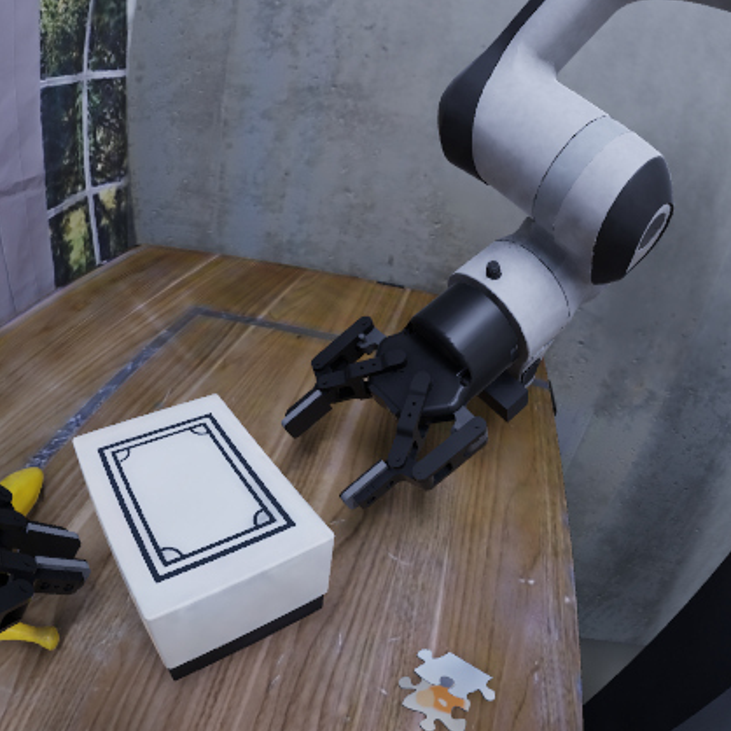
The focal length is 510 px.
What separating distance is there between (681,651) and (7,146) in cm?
106.8

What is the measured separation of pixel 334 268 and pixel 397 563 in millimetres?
592

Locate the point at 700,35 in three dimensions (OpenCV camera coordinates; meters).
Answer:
(0.486, -0.507, 0.533)

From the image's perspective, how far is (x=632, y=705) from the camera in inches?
19.78

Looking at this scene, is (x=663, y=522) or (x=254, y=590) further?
(x=663, y=522)

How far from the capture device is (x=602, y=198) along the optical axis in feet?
0.89

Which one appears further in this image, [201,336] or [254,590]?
[201,336]

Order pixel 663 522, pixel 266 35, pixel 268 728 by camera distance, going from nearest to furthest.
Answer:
pixel 268 728 < pixel 266 35 < pixel 663 522

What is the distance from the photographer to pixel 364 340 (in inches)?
15.36

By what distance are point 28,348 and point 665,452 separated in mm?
1080

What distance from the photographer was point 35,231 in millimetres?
634

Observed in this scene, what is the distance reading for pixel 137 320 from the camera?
0.63 metres

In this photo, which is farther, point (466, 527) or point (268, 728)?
point (466, 527)

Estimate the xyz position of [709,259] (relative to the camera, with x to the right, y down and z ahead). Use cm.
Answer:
(55.7, -18.5, 68.9)

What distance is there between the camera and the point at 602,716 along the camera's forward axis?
22.18 inches

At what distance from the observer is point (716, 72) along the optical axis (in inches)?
21.71

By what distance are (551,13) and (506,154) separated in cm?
11.1

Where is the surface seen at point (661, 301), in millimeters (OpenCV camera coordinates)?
(490, -115, 744)

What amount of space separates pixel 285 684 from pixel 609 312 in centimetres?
74.3

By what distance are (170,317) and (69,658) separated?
1.571 feet

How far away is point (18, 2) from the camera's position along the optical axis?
44.1cm

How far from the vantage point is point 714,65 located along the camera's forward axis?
547 millimetres

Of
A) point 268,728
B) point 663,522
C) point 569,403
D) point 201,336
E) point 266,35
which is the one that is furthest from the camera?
point 663,522
